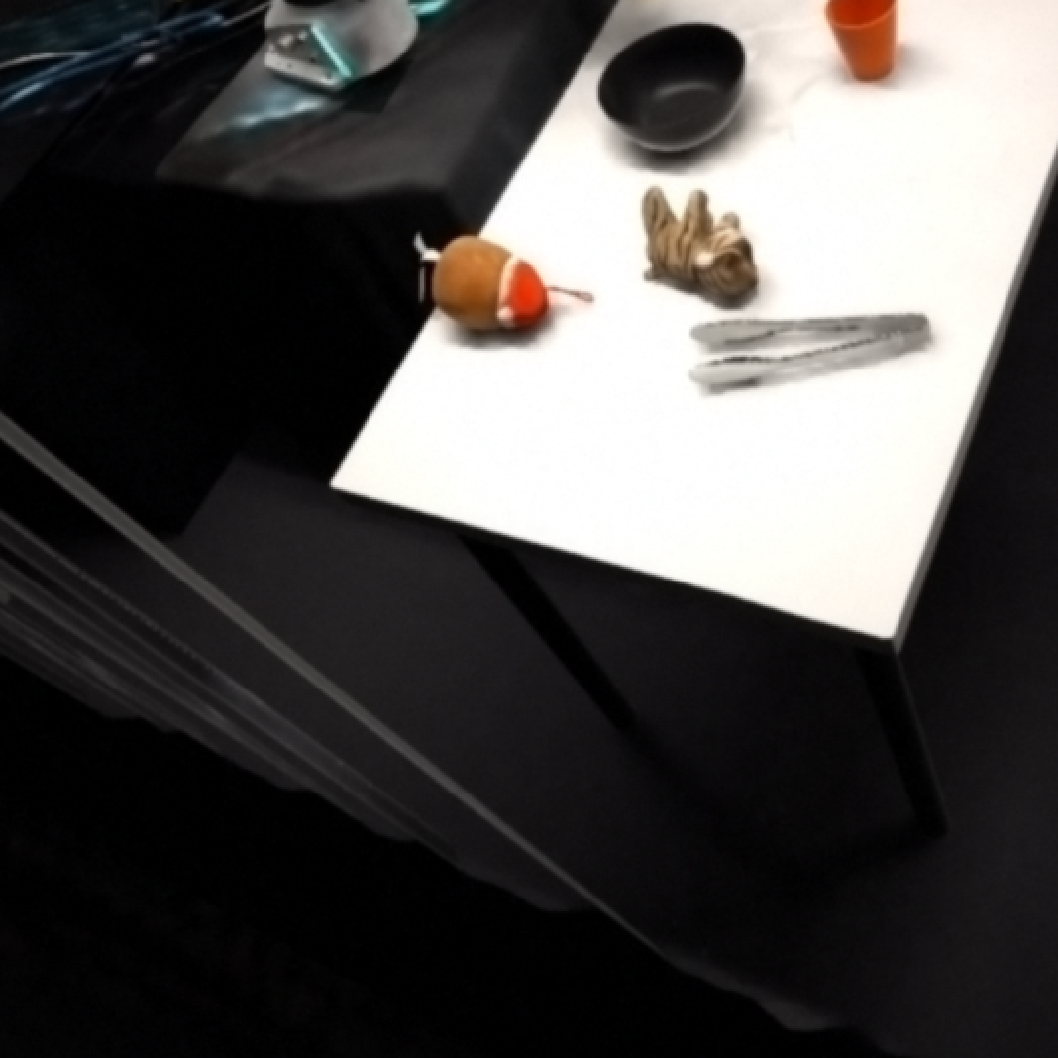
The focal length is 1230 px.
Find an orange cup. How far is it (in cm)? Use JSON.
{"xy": [872, 52], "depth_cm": 132.6}
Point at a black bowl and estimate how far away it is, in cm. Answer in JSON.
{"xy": [694, 82], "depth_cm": 145.0}
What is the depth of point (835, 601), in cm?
101.9
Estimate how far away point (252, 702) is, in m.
1.361
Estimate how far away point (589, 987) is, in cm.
162.4
